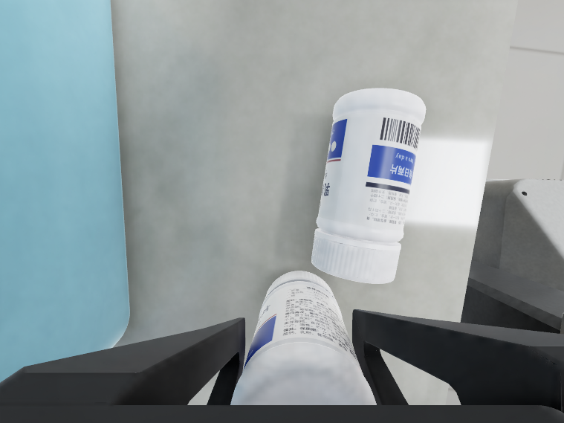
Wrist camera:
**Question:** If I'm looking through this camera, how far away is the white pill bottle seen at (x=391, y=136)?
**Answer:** 112 millimeters

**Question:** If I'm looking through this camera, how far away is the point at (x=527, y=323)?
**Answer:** 314 millimeters

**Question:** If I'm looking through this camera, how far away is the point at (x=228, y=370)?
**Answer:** 87 millimeters

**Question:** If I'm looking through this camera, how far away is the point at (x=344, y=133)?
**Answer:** 120 millimeters

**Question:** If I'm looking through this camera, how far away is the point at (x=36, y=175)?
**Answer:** 97 millimeters

